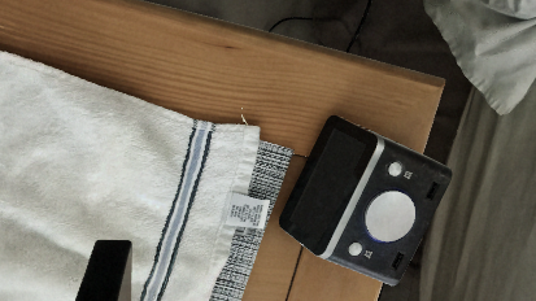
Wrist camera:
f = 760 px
Which way is the black box seen at column 393, row 193 from the fingertips, left or right, and how far? 107 mm to the right
Quick one: fingertip distance to the surface at column 82, row 273? 421 mm
Forward gap along the approach axis between gripper tips and the black box seen at column 393, row 193? 358 mm
Where do I need to move, side to side and up and down, to be pointing at the surface at column 196, row 296? 35 mm to the left / 211 mm down
What's the approach-axis offset to the surface at column 235, row 65 from the fingertips? 404 mm
How far ahead of the fingertips is the surface at column 196, row 296, measured along the gripper's pointing direction? 380 mm
How far apart sideways are the gripper tips and the surface at column 235, row 65, and in what direction? 6 mm to the left
